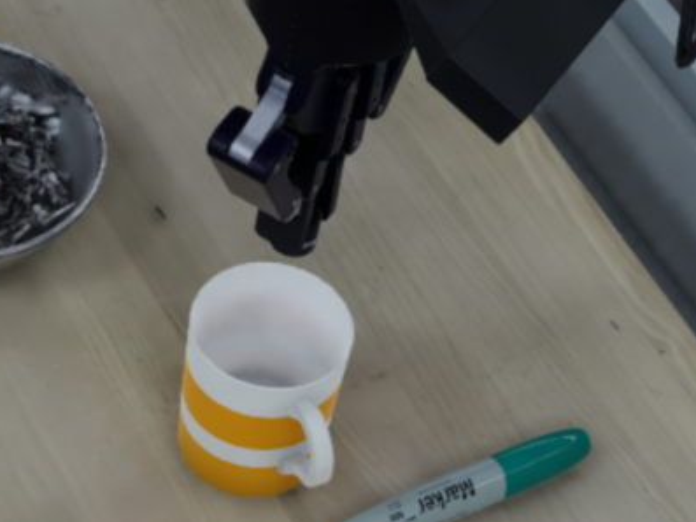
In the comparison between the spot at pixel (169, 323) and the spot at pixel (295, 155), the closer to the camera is the spot at pixel (295, 155).
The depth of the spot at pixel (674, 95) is 5.0 ft.
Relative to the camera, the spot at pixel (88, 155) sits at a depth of 4.3 ft.
